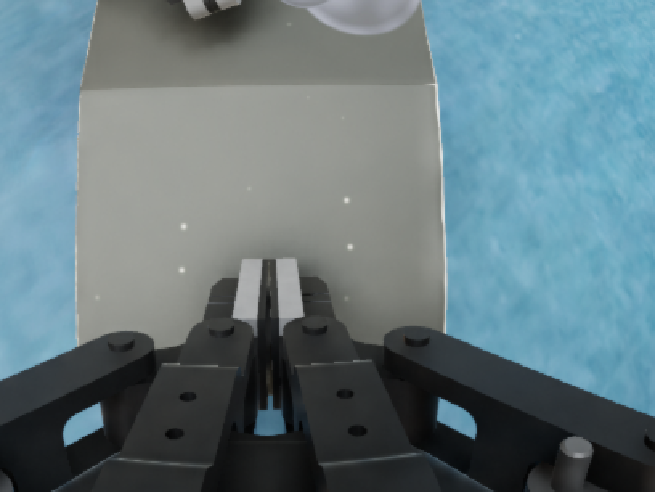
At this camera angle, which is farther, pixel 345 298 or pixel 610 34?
pixel 610 34

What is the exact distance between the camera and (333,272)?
16.9cm

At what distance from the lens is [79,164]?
0.164m

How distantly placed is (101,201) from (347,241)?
0.068 m

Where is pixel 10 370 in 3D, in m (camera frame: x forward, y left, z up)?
(0.223, 0.124, -0.052)

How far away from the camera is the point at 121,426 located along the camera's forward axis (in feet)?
0.353

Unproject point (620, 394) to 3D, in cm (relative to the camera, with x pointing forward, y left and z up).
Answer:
(24.1, -12.4, -6.4)

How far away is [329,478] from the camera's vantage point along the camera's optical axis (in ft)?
0.218

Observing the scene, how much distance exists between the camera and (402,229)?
0.560ft

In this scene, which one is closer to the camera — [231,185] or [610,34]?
[231,185]

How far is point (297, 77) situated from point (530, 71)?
164mm

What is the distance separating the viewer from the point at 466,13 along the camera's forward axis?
296 mm

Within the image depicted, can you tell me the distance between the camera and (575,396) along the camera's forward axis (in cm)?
9.3

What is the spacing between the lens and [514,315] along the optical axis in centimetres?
24.8

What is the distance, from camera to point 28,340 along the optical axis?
22.8cm

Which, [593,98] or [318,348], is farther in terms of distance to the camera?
[593,98]

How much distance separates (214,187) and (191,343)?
66 millimetres

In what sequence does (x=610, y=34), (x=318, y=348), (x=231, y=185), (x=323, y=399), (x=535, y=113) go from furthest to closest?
(x=610, y=34), (x=535, y=113), (x=231, y=185), (x=318, y=348), (x=323, y=399)

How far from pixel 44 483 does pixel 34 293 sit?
16.2 cm

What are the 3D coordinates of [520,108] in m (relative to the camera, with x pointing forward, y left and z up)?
(0.280, -0.092, 0.063)

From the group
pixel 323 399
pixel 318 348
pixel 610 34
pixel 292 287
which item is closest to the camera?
pixel 323 399
